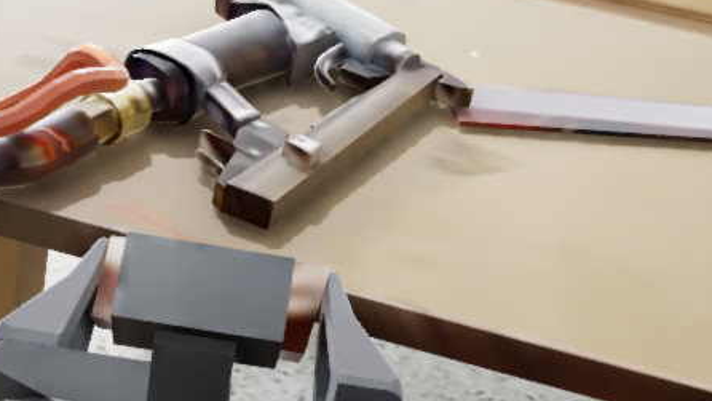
1. What's the camera depth reading for the orange air hose seen at column 106, row 69?
roughly 0.547 m
2. From where this photo was taken, how far away is point column 406, row 186?
roughly 0.711 m
3. Which has the lower depth value, the gray metal strip seen at column 577, row 117 or point column 529, row 222?
point column 529, row 222
4. What's the depth of point column 315, row 139 in this frame?
roughly 0.692 m
